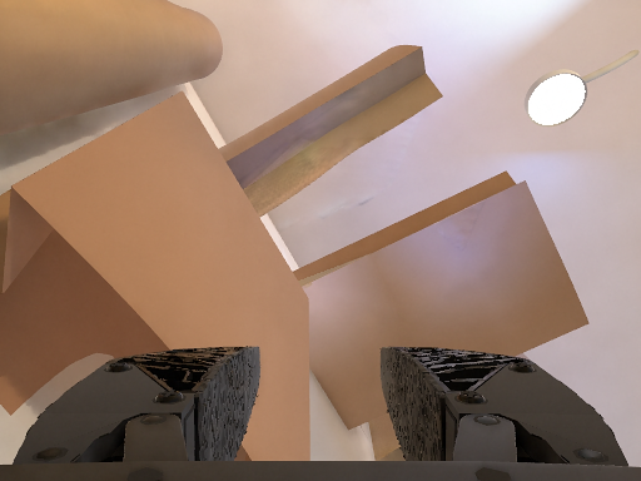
greater camera distance (the surface at (219, 392), the standing brown paper bag seen at (394, 78)) - The standing brown paper bag seen at (394, 78)
farther target (the surface at (164, 415), the surface at (28, 302)) - The surface at (28, 302)
depth at the surface at (453, 267) - 63.2cm
